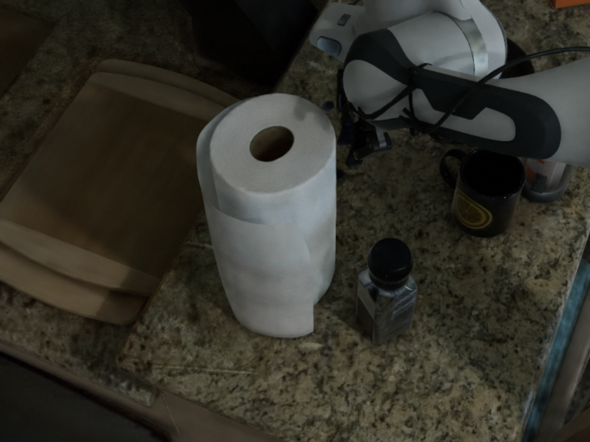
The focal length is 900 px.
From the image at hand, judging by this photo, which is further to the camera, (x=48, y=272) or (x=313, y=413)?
(x=48, y=272)

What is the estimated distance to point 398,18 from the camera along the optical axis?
0.957 metres

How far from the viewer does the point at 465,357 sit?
1130mm

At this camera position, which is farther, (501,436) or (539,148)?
(501,436)

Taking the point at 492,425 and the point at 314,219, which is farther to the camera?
the point at 492,425

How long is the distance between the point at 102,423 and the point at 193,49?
2.123 ft

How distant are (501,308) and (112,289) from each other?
54.6cm

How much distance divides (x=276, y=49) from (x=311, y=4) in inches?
4.84

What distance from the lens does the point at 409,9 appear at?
94.6 centimetres

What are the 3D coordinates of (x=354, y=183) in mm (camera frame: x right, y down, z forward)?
(84, -52, 1273)

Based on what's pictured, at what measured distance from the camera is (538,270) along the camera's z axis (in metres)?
1.190

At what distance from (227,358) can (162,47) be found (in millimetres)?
659

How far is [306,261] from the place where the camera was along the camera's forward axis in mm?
987

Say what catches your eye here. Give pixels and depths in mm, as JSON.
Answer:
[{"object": "white paper towel roll", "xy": [277, 260], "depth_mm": 971}, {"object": "wooden cutting board", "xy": [101, 298], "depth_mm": 1301}, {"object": "clear bottle", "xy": [378, 311], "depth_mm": 1060}]

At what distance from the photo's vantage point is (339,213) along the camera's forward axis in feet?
4.094

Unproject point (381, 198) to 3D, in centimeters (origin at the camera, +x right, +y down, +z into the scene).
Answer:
(12.0, -3.2, 125.9)

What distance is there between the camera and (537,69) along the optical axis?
1370mm

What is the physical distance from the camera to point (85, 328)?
1296mm
